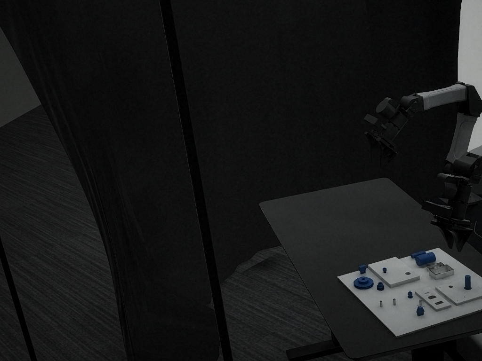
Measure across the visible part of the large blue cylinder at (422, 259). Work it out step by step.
Actual size: about 6.5 cm
Endpoints: (415, 261), (435, 256)
Apparent size = sqrt((435 - 415)^2 + (261 - 256)^2) = 21 px
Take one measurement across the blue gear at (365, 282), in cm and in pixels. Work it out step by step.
Actual size: about 6.3 cm
Endpoints: (353, 282), (373, 282)
Apparent size = 373 - 353 = 20 px
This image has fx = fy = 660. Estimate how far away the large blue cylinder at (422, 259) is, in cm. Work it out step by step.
Distance from the camera = focal length * actual size / apparent size = 660 * 6.5 / 21 = 204.3 cm
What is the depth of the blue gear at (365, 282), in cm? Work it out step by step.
Distance from the camera = focal length * actual size / apparent size = 660 * 6.3 / 20 = 207.9 cm
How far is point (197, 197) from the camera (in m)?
1.451
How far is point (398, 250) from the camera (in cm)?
229.4
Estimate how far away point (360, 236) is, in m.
2.435
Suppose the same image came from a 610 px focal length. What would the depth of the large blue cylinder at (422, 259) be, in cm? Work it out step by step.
Distance from the camera = focal length * actual size / apparent size = 610 * 6.5 / 21 = 188.8 cm
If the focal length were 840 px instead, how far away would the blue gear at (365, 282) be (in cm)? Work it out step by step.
Distance from the camera = focal length * actual size / apparent size = 840 * 6.3 / 20 = 264.6 cm
